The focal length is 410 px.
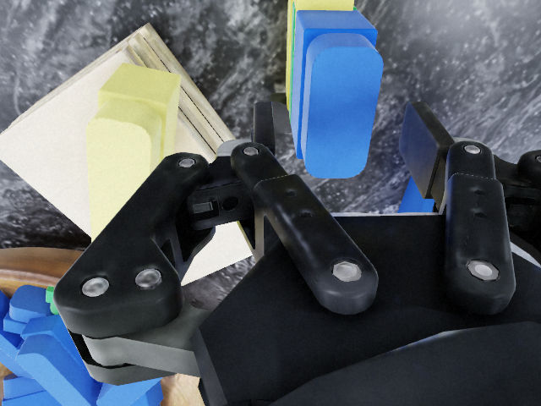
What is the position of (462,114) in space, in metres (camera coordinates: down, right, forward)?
(-0.064, 0.140, 0.298)

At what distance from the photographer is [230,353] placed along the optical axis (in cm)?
7.1

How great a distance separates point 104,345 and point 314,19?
16.2 centimetres

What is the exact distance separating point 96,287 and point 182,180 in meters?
0.039

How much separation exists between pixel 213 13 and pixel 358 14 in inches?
4.10

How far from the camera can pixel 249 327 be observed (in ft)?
0.247

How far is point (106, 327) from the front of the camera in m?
0.079

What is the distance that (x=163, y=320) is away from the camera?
0.268 ft

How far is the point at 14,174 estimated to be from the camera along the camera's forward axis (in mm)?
331

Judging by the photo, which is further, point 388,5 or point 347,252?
point 388,5

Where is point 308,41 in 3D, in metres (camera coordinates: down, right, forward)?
(-0.069, 0.016, 0.175)

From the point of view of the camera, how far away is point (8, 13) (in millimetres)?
257

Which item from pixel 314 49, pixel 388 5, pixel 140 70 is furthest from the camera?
pixel 388 5

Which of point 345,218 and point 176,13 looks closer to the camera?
point 345,218

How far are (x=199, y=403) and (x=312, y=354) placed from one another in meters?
0.436

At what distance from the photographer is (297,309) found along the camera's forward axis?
3.06 inches

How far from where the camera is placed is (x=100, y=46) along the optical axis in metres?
0.269
